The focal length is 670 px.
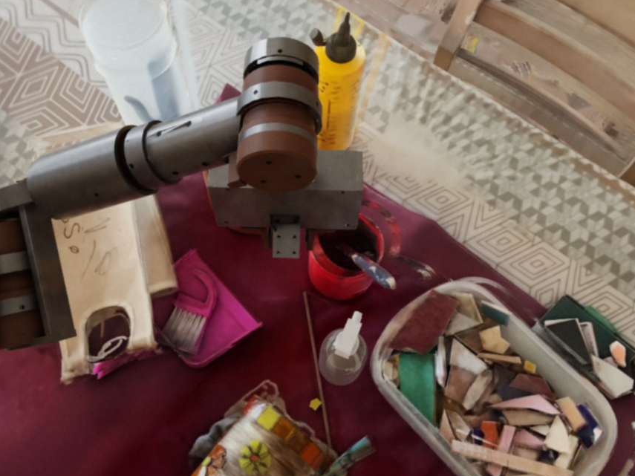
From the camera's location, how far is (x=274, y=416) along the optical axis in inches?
29.03

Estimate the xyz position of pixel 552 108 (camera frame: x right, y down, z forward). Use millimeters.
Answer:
(409, -226, 1158)

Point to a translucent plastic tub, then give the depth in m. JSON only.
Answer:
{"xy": [537, 347], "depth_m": 0.833}

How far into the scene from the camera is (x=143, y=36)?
727mm

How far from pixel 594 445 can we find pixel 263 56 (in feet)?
2.060

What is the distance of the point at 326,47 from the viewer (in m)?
0.819

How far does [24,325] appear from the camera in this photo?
584mm

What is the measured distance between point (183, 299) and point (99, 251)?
0.407 ft

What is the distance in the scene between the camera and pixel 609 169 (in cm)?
115.0

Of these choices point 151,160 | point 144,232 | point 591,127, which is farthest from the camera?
point 591,127

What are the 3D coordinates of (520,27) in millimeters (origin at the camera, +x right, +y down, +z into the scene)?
(334, -346, 1096)

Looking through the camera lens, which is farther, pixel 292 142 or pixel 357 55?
pixel 357 55

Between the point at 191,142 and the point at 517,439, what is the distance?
1.826 ft

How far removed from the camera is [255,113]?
45.6 cm

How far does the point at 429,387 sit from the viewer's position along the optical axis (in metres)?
0.818

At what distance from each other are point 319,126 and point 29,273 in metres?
0.303

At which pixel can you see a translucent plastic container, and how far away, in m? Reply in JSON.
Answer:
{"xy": [138, 82], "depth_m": 0.767}

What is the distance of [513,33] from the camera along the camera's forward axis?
1.110m

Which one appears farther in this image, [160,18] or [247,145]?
[160,18]

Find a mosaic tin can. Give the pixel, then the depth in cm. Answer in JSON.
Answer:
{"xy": [278, 464], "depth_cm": 72.1}
